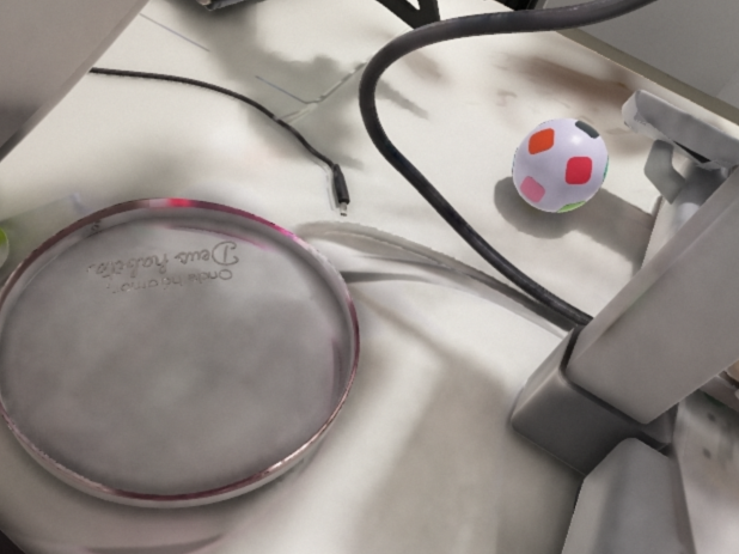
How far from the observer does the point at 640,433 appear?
0.27m

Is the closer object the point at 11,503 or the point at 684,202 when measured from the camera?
the point at 11,503

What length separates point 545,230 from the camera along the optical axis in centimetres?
44.0

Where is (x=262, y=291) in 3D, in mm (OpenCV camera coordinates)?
(-61, 8, 335)

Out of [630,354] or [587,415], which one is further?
[587,415]

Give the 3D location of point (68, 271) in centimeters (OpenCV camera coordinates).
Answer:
(-16.0, -0.3, 31.2)

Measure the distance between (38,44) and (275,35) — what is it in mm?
447

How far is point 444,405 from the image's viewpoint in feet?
1.05

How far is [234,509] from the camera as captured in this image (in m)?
0.26

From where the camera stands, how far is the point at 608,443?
0.940 feet

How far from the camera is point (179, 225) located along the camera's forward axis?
13.81 inches

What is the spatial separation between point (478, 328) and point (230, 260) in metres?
0.16

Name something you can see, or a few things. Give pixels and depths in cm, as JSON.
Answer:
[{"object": "thin black cable", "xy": [342, 194], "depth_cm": 39.6}, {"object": "grey plate", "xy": [188, 366], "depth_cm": 29.5}, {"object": "white ball", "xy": [544, 166], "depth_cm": 40.7}]

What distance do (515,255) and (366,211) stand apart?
0.11 meters

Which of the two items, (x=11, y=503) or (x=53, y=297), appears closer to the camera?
(x=11, y=503)

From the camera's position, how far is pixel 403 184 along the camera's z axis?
43.1 centimetres

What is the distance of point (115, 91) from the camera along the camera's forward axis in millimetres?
416

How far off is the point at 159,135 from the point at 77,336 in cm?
16.6
